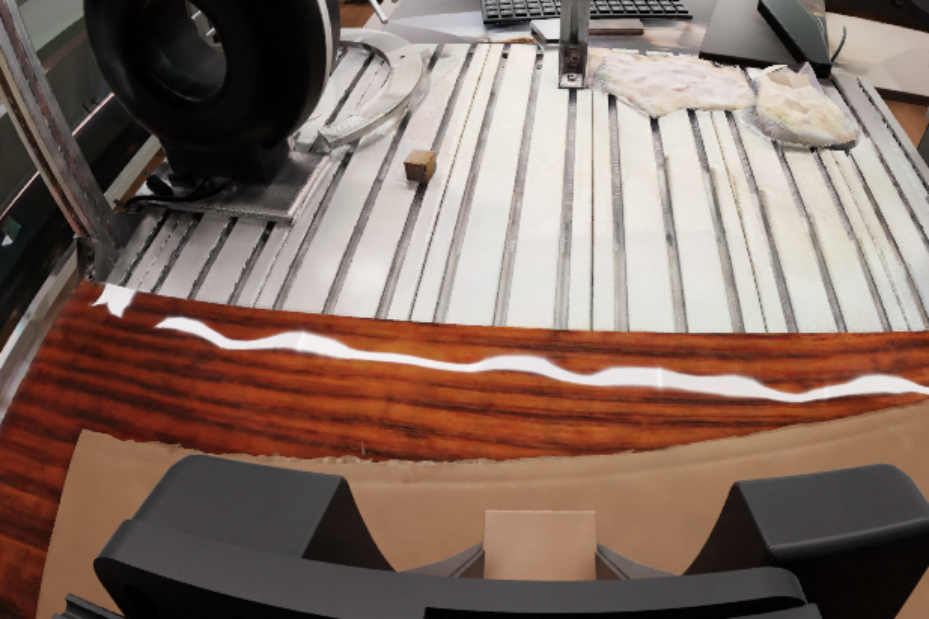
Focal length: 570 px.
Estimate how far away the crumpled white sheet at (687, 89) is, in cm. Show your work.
Real size ≈ 17.3 cm
Edge pixels: (587, 75), (746, 98)
Size in pixels = √((746 - 587)² + (98 - 75)²) = 161 px
Depth = focal length × real size / size in pixels = 570 × 17.3 / 161 = 61.2 cm
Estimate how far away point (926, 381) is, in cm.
32.5
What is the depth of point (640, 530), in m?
0.26
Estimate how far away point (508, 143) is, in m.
0.50
